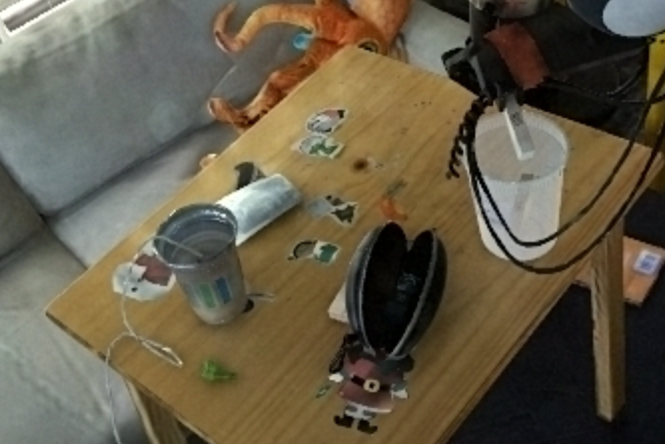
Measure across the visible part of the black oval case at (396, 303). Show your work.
True span ≈ 9.6 cm
Opposite edges: (345, 294), (436, 311)
Apparent span = √((436 - 345)² + (311 - 294)²) = 93 px
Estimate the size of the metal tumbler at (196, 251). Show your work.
True span ≈ 13.8 cm
Opposite edges: (190, 204), (207, 321)
Apparent span = √((207 - 190)² + (321 - 204)²) = 118 px
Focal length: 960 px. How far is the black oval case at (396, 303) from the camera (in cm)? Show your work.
Distance = focal length · true span / apparent span = 960 · 9.6 / 93 = 99.1 cm
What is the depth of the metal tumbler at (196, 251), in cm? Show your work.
Distance = focal length · true span / apparent span = 960 · 13.8 / 118 = 112.3 cm
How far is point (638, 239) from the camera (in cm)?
174.3
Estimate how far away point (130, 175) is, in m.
2.181
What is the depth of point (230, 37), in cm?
216.5
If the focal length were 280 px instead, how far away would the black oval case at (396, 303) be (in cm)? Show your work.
Distance = focal length · true span / apparent span = 280 · 9.6 / 93 = 28.9 cm
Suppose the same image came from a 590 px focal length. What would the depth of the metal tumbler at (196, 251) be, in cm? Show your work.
Distance = focal length · true span / apparent span = 590 · 13.8 / 118 = 69.0 cm
